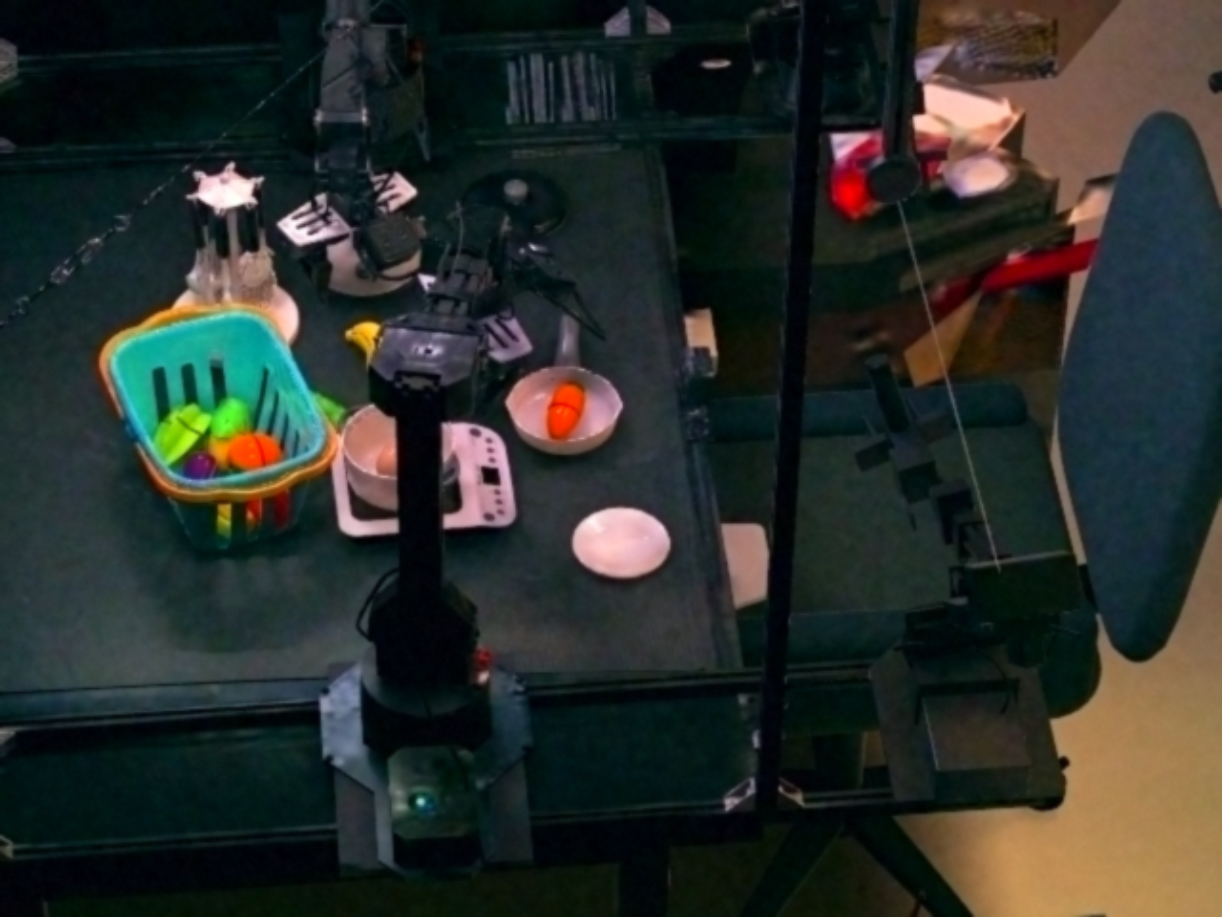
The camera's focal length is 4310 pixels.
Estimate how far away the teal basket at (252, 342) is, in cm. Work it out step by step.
True size ≈ 19.2 cm
Edge pixels: (143, 463), (303, 379)
Size in pixels = √((303 - 143)² + (463 - 379)²) = 181 px
Distance = focal length × true size / size in pixels = 4310 × 19.2 / 181 = 457.2 cm
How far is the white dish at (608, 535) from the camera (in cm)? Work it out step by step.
True size ≈ 9.9 cm
Edge pixels: (572, 543), (670, 543)
Size in pixels = 670 - 572 = 98 px
Distance = focal length × true size / size in pixels = 4310 × 9.9 / 98 = 435.4 cm
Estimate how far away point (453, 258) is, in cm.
412.8
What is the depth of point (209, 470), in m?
4.43
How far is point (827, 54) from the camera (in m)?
4.85
